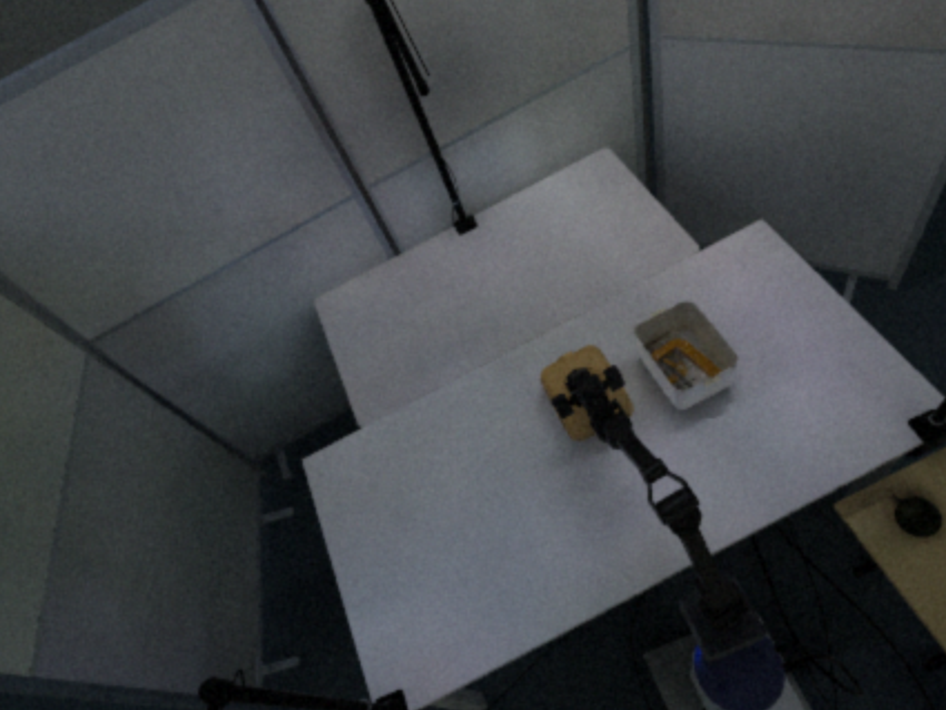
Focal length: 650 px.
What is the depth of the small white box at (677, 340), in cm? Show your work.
True size: about 27.0 cm
Opposite edges: (656, 311), (715, 393)
Size in pixels = sqrt((715 - 656)^2 + (393 - 311)^2) = 101 px
Distance from the camera = focal length * true size / size in pixels = 650 * 27.0 / 101 = 173.8 cm
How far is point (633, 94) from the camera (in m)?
2.24
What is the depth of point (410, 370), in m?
2.06
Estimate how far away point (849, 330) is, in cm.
175.7
